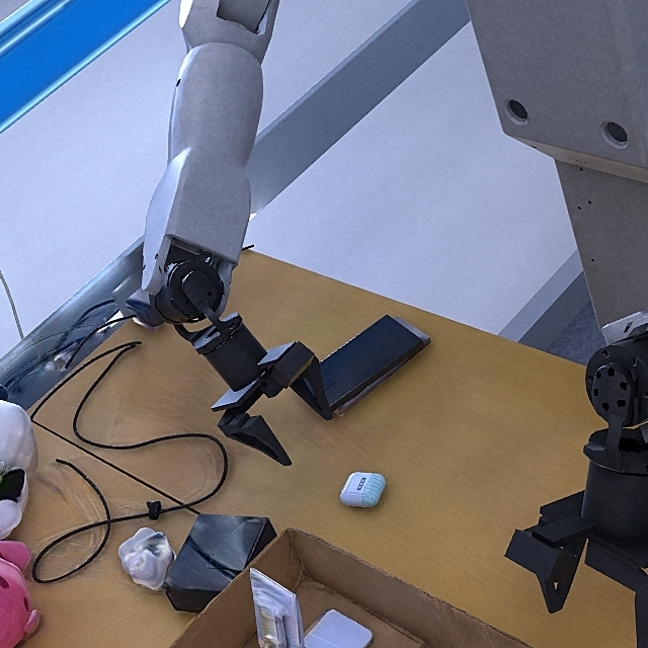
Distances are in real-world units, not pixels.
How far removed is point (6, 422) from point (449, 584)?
614 mm

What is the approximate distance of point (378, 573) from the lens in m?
1.431

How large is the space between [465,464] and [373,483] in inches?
4.23

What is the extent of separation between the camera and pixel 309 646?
1473 mm

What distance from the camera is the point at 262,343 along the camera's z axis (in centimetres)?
189.2

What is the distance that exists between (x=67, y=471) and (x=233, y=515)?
12.75 inches

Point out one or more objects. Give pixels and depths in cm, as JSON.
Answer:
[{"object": "black cable", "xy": [152, 510], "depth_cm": 169.3}, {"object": "earbud case", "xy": [367, 487], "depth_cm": 160.5}]

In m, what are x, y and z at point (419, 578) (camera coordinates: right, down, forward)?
(0.102, 0.272, 1.511)

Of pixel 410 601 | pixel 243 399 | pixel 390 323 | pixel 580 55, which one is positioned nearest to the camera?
pixel 580 55

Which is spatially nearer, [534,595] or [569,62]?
[569,62]

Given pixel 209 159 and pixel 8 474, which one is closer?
pixel 209 159

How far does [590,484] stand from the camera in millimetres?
1068

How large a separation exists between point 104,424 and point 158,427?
3.36 inches

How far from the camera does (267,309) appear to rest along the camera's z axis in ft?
6.381

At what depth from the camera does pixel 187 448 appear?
1785 millimetres

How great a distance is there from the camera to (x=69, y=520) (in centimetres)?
175.5

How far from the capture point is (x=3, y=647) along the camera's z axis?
1.579 metres

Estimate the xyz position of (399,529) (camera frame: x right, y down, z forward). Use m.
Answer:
(0.084, 0.228, 1.572)
